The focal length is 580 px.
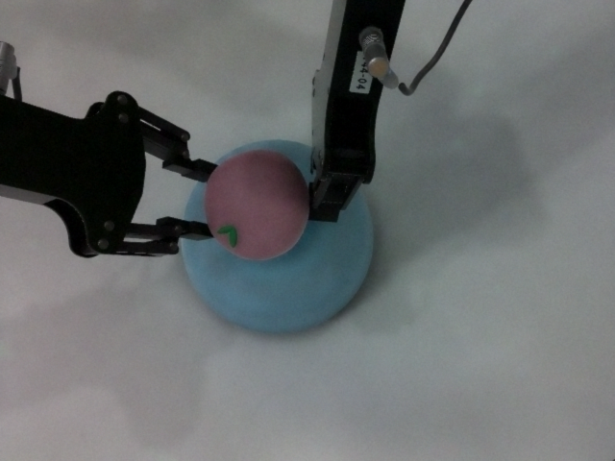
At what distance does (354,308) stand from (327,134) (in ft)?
0.656

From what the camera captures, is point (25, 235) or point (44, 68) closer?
point (25, 235)

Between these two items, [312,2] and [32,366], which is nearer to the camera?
[32,366]

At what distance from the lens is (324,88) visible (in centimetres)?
29.3

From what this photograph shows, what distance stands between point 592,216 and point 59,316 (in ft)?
1.389

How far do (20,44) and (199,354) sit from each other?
1.006 feet

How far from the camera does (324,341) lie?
17.42 inches

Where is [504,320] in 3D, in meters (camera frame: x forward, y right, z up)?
(0.445, 0.150, -0.068)

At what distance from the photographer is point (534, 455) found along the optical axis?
42.3 centimetres

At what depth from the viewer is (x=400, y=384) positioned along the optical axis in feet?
1.427

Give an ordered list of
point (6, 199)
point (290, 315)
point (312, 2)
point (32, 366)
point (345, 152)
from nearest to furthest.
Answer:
1. point (345, 152)
2. point (290, 315)
3. point (32, 366)
4. point (6, 199)
5. point (312, 2)

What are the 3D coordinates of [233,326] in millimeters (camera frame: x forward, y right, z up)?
(445, -56, -73)

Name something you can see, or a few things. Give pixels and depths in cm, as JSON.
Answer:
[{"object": "pink peach", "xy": [260, 205], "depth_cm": 31.9}]

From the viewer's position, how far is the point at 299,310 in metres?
0.403

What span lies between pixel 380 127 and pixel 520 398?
0.236 metres

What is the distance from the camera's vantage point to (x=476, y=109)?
0.483 m

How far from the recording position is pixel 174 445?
1.401 ft

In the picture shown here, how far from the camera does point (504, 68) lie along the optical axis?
0.490 meters
